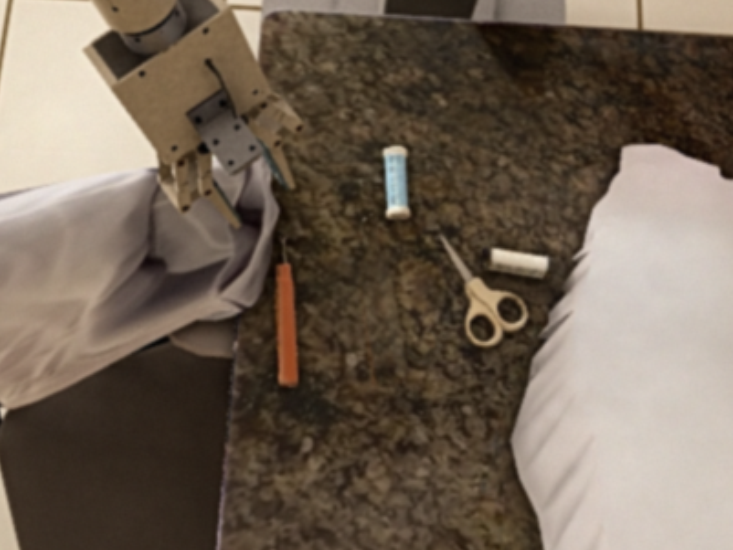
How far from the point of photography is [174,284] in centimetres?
76.2

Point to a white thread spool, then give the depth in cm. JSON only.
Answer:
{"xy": [536, 269], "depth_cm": 77.0}

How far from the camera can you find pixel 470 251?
31.09 inches

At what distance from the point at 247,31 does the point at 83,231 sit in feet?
3.758

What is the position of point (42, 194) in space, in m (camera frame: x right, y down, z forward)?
(-0.253, -0.063, 0.703)

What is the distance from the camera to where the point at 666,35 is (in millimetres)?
842

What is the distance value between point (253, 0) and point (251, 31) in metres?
0.067

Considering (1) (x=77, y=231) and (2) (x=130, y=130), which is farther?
(2) (x=130, y=130)

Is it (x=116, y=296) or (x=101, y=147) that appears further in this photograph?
(x=101, y=147)

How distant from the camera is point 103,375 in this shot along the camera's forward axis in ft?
3.660

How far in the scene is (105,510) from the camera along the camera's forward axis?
42.54 inches

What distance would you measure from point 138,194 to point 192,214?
0.179 ft

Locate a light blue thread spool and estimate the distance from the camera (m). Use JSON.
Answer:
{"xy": [397, 156], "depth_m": 0.784}

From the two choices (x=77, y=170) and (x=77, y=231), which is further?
(x=77, y=170)

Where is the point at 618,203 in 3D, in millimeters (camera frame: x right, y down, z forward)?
(216, -62, 778)

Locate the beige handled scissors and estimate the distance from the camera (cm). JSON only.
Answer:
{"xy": [474, 285], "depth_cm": 77.6}

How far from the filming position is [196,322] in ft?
2.587

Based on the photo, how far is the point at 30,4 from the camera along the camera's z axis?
173.3cm

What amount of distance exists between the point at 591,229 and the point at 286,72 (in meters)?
0.305

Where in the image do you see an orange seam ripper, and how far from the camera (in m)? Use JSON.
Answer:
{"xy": [286, 357], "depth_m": 0.755}

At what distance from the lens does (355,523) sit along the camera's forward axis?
0.739 metres
